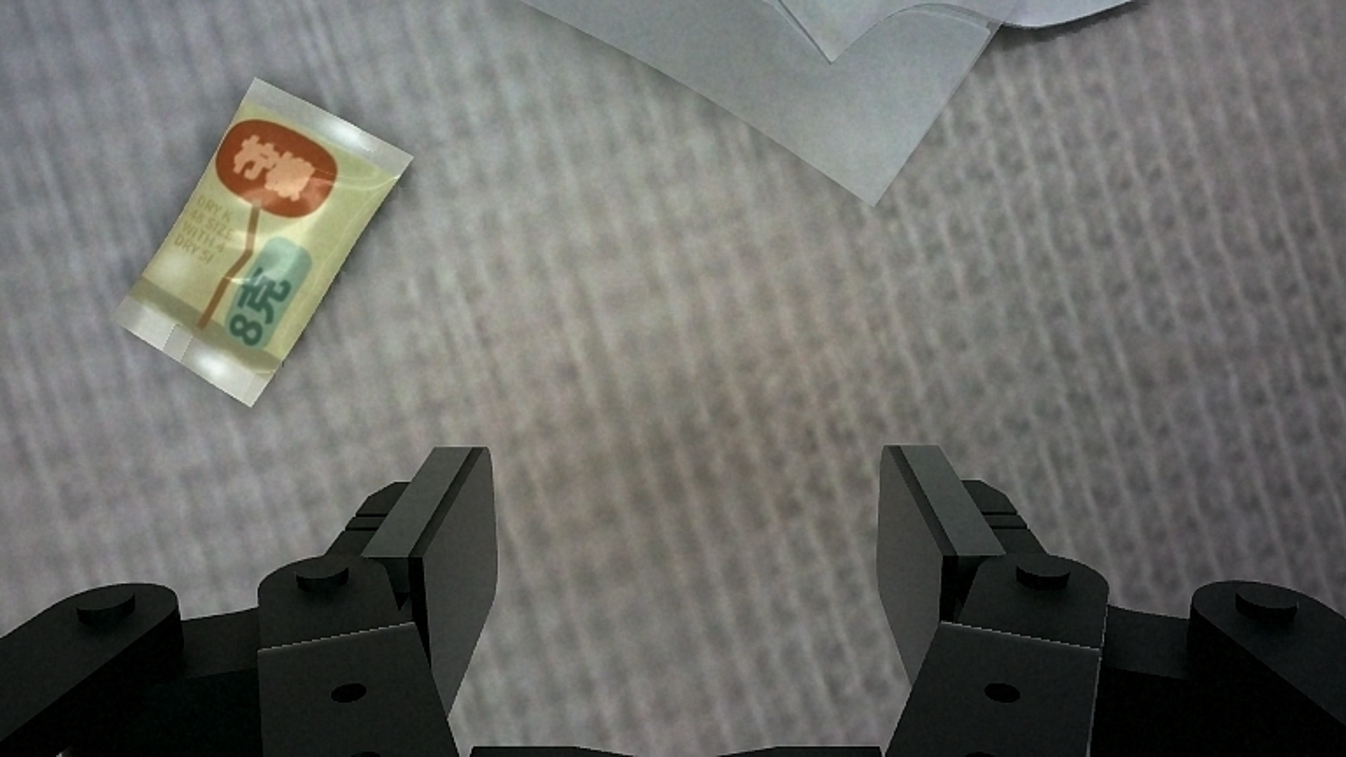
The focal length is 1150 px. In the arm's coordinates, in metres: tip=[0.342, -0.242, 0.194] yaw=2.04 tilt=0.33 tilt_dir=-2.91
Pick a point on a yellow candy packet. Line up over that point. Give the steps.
Yellow candy packet: pixel (249, 258)
Spot straight below the gripper: (653, 478)
Error right in the picture ≈ -0.088 m
Error up in the picture ≈ 0.049 m
Picture right, in the arm's axes = (cos(yaw), sin(yaw)) = (cos(2.04), sin(2.04)) = (-0.452, 0.892)
Picture up, in the arm's axes = (-sin(yaw), cos(yaw)) = (-0.892, -0.452)
Move = error right × picture right + error up × picture up = -0.088 × (-0.452, 0.892) + 0.049 × (-0.892, -0.452) = (-0.004, -0.101) m
Target = tip + move = (0.342, -0.242) + (-0.004, -0.101) = (0.338, -0.343) m
Distance to move = √((-0.004)² + (-0.101)²) = 0.101 m
Already lined up (within 0.02 m)? 0.101 ≥ 0.02, so no
